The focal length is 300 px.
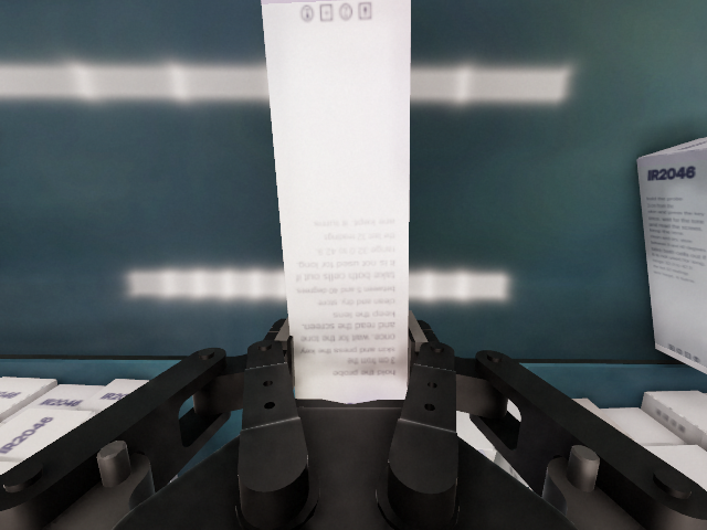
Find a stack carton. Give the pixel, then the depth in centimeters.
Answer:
(678, 410), 24.1 centimeters

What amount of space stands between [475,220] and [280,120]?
0.188m

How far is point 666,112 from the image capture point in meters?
0.223

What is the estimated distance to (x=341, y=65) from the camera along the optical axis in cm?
9.7

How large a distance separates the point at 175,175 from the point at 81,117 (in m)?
0.078

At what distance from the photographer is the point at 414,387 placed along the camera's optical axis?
3.05 inches

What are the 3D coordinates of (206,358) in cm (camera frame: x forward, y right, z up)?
(9.9, -4.9, -3.1)

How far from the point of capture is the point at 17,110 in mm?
224

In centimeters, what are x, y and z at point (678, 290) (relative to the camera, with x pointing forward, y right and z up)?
(22.8, 25.1, -2.0)

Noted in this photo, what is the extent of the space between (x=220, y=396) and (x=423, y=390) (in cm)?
6.8

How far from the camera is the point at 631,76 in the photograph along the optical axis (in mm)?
218

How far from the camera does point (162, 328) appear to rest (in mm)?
263

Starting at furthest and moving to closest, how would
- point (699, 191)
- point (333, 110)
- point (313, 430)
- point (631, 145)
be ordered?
point (631, 145), point (699, 191), point (333, 110), point (313, 430)

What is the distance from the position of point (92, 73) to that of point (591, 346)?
0.461m

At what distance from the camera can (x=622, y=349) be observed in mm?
266

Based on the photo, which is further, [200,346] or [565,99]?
[200,346]

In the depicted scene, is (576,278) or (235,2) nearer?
(235,2)

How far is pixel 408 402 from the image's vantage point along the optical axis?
71 mm
